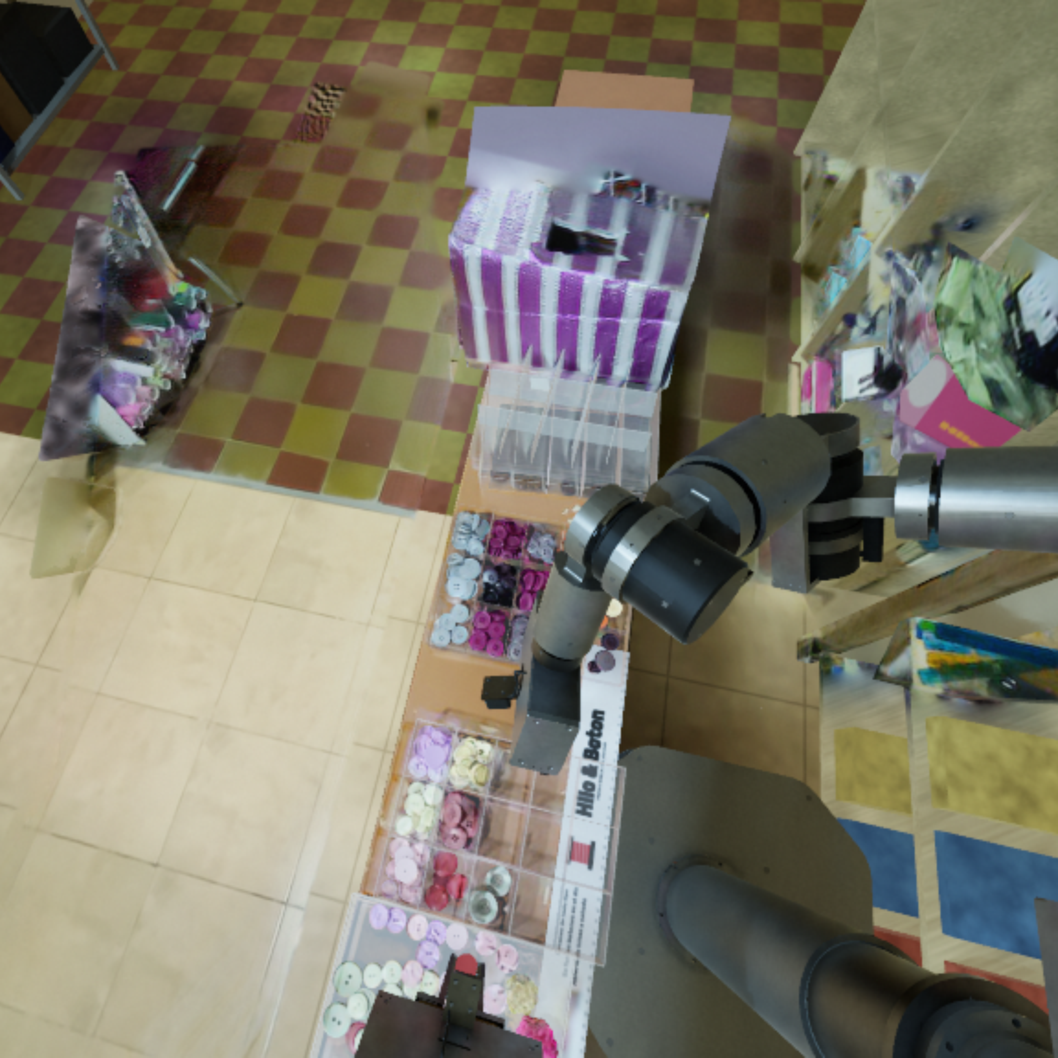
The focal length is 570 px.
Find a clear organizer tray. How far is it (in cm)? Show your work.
Pixel: (561, 886)
Edges: (393, 813), (615, 867)
Size in pixels = √((615 − 393)² + (867 − 813)²) = 228 px
Physical size ≈ 24.9 cm
Distance from the camera = focal length × physical size / size in pixels = 570 × 24.9 / 228 = 62.2 cm
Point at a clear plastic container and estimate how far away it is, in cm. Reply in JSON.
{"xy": [559, 987], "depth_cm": 58.0}
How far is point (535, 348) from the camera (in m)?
0.788
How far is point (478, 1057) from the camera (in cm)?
45.7
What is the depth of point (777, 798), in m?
1.211
